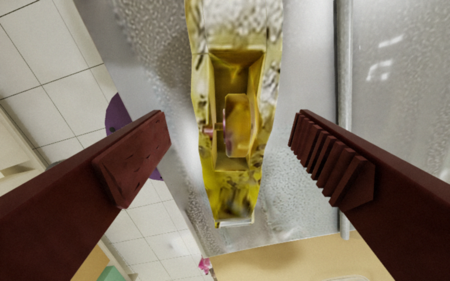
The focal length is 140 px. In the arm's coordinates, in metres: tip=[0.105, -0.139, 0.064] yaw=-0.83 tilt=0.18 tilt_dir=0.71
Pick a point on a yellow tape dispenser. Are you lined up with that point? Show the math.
Yellow tape dispenser: at (249, 36)
Spot straight below the gripper: (229, 125)
Error right in the image ≈ 0.009 m
Error up in the image ≈ 0.046 m
Image right, in the arm's axes = (cos(yaw), sin(yaw)) = (cos(-0.83), sin(-0.83)) = (0.675, -0.738)
Image up, in the arm's axes = (-sin(yaw), cos(yaw)) = (0.738, 0.675)
Move = error right · image right + error up · image up = 0.009 · (0.675, -0.738) + 0.046 · (0.738, 0.675) = (0.040, 0.024) m
New position = tip + move = (0.105, -0.139) + (0.040, 0.024) = (0.145, -0.115) m
Length of the move = √(0.040² + 0.024²) = 0.047 m
Lined up (within 0.02 m)? 0.047 ≥ 0.02, so no
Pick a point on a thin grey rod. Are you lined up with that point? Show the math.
Thin grey rod: at (343, 8)
Spot straight below the gripper: (229, 125)
Error right in the image ≈ 0.087 m
Error up in the image ≈ 0.079 m
Image right, in the arm's axes = (cos(yaw), sin(yaw)) = (cos(-0.83), sin(-0.83)) = (0.675, -0.738)
Image up, in the arm's axes = (-sin(yaw), cos(yaw)) = (0.738, 0.675)
Move = error right · image right + error up · image up = 0.087 · (0.675, -0.738) + 0.079 · (0.738, 0.675) = (0.117, -0.011) m
New position = tip + move = (0.105, -0.139) + (0.117, -0.011) = (0.222, -0.150) m
Length of the move = √(0.117² + (-0.011)²) = 0.118 m
Lined up (within 0.02 m)? 0.118 ≥ 0.02, so no
